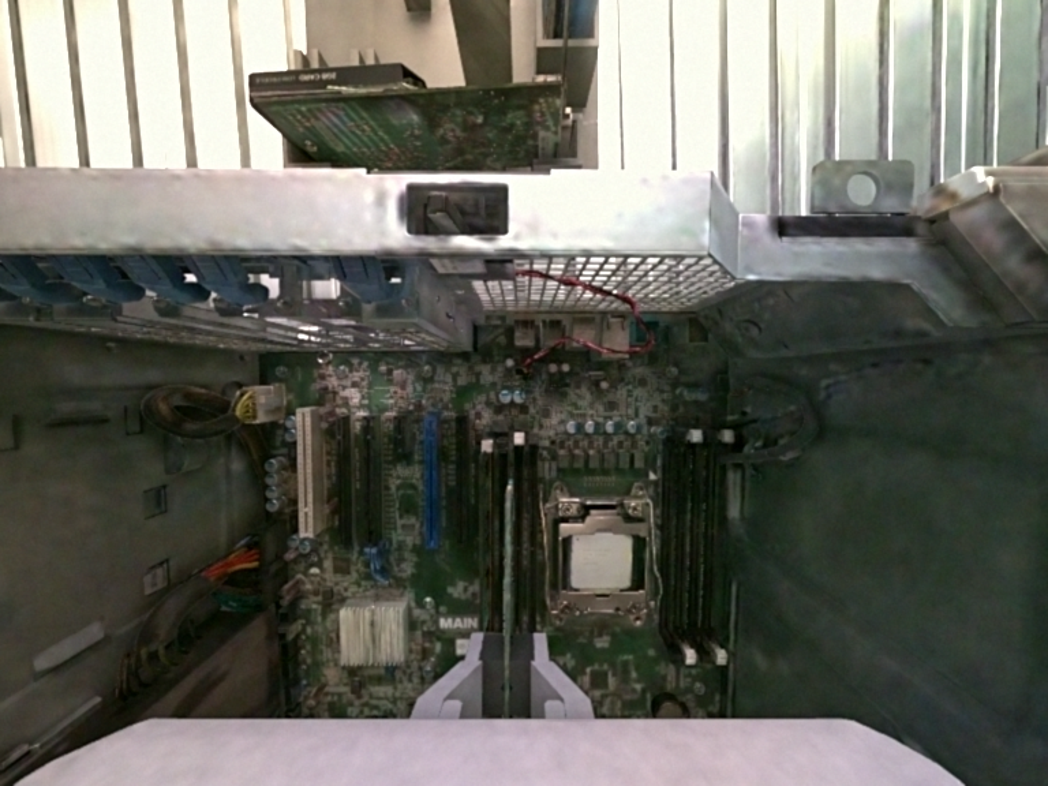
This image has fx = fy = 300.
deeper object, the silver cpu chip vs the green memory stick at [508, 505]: silver cpu chip
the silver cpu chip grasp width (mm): 44
